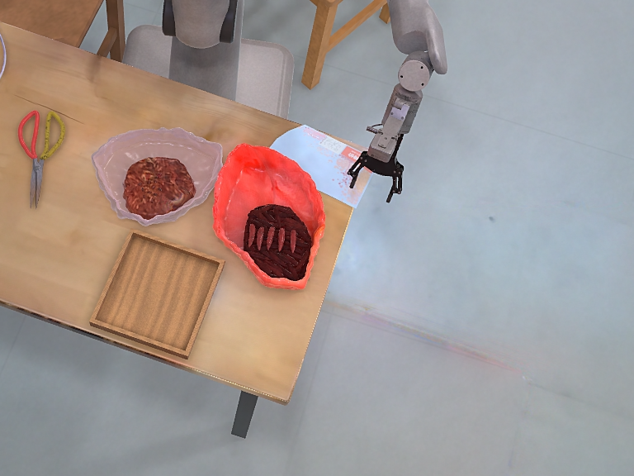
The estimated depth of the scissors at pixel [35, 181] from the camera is 1.94 metres.
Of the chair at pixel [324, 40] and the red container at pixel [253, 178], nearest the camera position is the red container.
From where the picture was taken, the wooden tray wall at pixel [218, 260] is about 1.90 metres away.
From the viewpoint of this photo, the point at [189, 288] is 1.89 metres away.
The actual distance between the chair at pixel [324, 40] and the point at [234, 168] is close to 0.92 metres.
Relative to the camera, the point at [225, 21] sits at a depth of 2.00 metres.
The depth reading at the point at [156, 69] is 2.63 metres.
